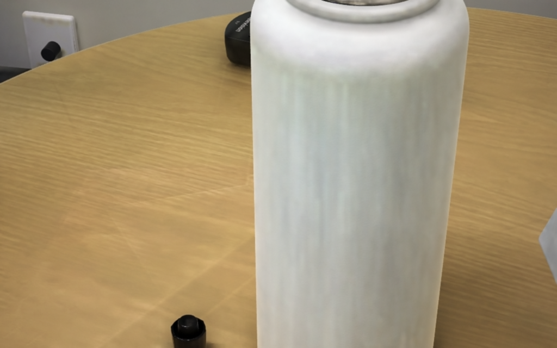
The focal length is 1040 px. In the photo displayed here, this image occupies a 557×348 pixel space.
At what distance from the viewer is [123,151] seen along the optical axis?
691 millimetres

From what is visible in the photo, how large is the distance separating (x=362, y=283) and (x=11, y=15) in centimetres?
97.4

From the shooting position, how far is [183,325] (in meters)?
0.52

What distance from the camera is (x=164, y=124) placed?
0.72 meters

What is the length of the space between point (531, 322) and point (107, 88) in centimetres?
35.5

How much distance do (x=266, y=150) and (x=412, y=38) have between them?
8.3cm

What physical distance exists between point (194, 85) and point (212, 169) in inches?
4.18

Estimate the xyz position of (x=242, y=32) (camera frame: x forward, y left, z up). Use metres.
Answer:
(0.770, 0.027, 0.105)

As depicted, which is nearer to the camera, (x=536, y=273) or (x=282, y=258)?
(x=282, y=258)

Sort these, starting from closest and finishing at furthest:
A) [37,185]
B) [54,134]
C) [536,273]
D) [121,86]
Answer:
[536,273] < [37,185] < [54,134] < [121,86]

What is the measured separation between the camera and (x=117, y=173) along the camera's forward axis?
67.2 centimetres

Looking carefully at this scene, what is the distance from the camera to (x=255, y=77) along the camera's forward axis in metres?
0.43

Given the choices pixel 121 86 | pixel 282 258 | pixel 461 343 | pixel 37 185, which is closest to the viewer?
pixel 282 258

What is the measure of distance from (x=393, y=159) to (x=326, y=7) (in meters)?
0.07

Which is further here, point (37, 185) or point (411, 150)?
point (37, 185)

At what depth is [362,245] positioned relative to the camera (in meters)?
0.44

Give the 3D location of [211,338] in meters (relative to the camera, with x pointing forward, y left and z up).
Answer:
(0.551, 0.035, -0.087)

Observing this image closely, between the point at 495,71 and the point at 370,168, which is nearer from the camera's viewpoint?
the point at 370,168

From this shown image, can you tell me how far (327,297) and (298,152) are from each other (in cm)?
7.6

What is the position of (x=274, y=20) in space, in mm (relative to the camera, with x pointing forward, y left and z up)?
(408, 2, 60)

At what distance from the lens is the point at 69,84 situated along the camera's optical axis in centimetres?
76.2

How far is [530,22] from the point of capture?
836mm

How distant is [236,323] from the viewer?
1.838 feet
